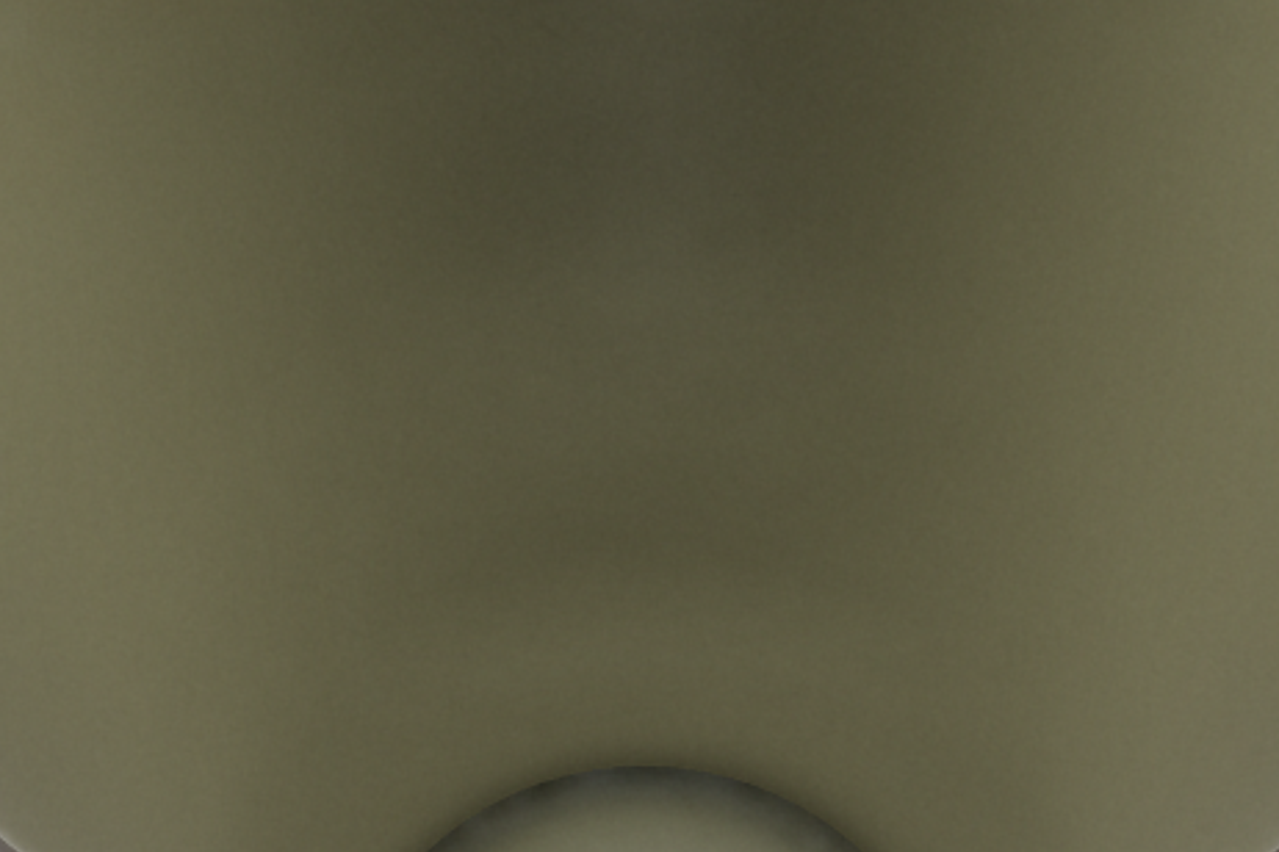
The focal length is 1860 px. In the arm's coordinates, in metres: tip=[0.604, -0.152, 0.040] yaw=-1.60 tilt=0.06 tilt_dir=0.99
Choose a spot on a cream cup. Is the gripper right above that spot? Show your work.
Cream cup: at (524, 521)
Going straight down, the gripper lands at: (586, 557)
Error right in the image: about -0.005 m
Error up in the image: about 0.005 m
Image right, in the arm's axes = (cos(yaw), sin(yaw)) = (cos(-1.60), sin(-1.60)) = (-0.029, -1.000)
Image up, in the arm's axes = (-sin(yaw), cos(yaw)) = (1.000, -0.029)
Move = error right * image right + error up * image up = -0.005 * (-0.029, -1.000) + 0.005 * (1.000, -0.029) = (0.005, 0.005) m
Goal = tip + move = (0.604, -0.152) + (0.005, 0.005) = (0.609, -0.147) m
Length of the move = sqrt(0.005^2 + 0.005^2) = 0.007 m
Lined up (within 0.02 m)? 0.007 < 0.02, so yes
